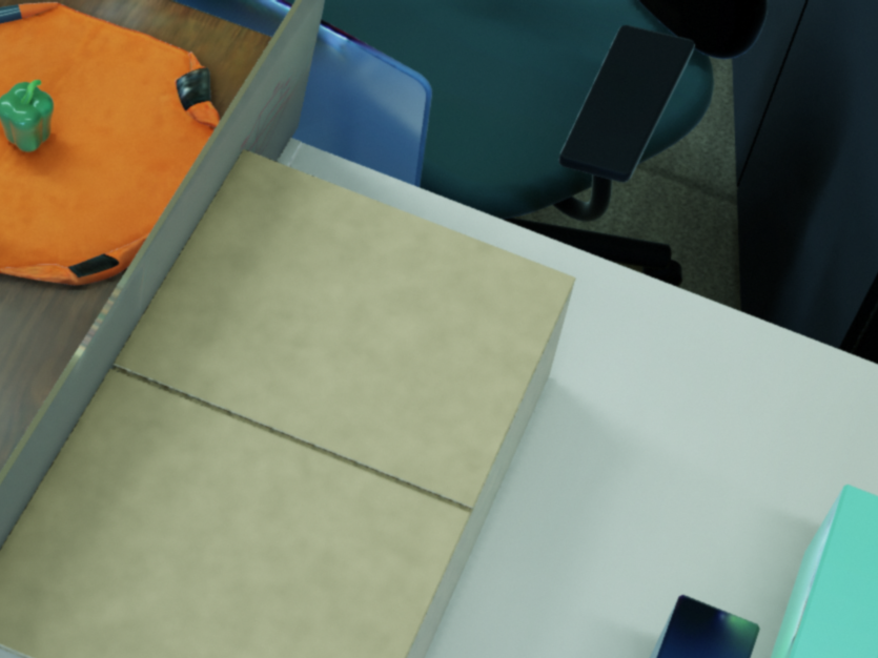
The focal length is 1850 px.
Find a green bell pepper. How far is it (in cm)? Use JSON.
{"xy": [22, 114], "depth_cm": 165.1}
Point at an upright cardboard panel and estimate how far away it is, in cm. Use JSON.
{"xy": [261, 130], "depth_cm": 171.0}
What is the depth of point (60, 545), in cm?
144.0
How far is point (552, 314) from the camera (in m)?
1.614
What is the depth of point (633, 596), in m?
1.666
